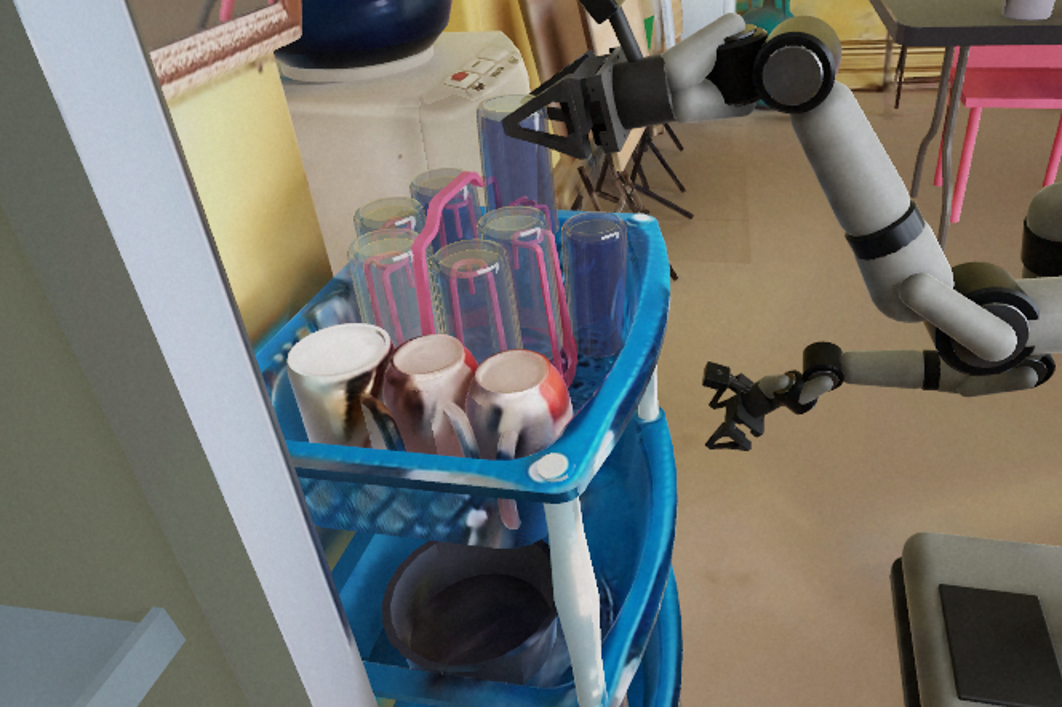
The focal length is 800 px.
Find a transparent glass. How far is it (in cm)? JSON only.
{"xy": [590, 320], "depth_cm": 79.1}
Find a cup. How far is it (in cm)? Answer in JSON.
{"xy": [336, 387], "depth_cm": 59.9}
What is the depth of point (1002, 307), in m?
0.68
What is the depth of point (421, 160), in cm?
89.0
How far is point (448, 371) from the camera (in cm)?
60.4
